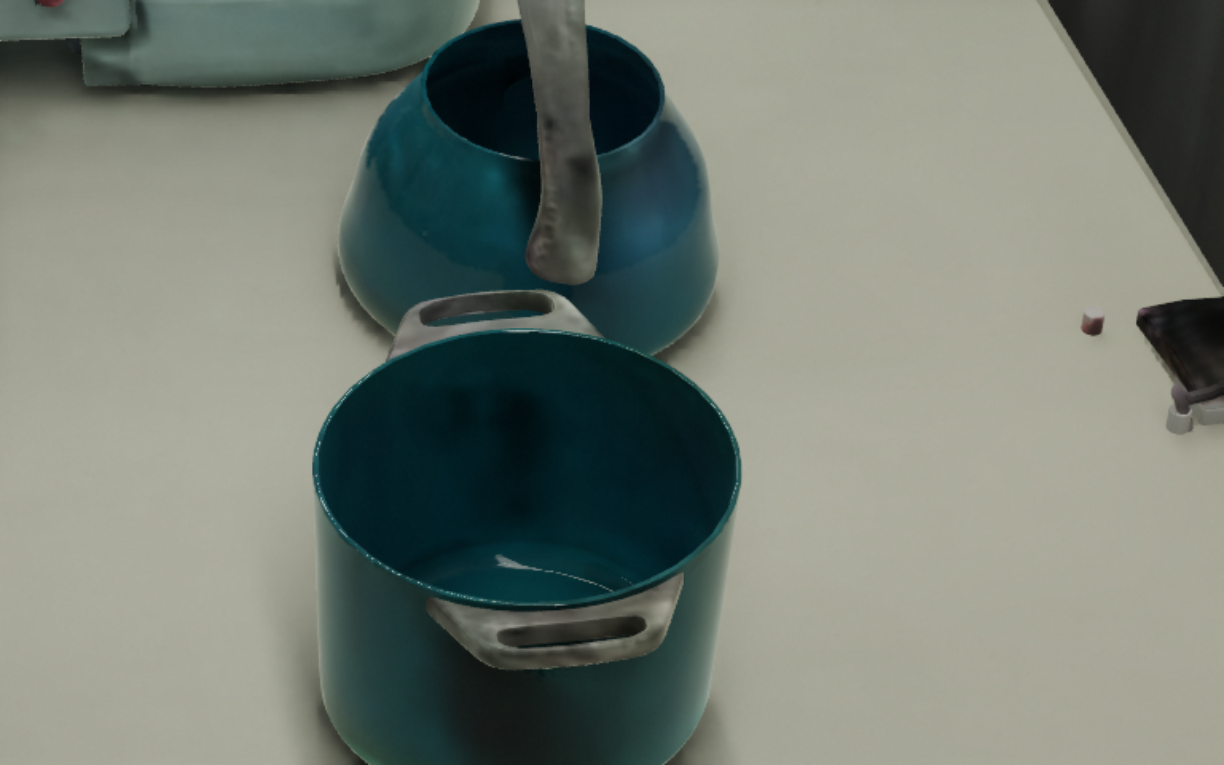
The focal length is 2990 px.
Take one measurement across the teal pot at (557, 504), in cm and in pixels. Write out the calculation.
Actual span ≈ 10.8 cm
Opposite edges: (314, 527), (734, 527)
Apparent span = 734 - 314 = 420 px
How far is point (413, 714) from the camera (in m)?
0.779
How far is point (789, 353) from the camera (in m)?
0.961
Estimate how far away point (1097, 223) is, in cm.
102.5
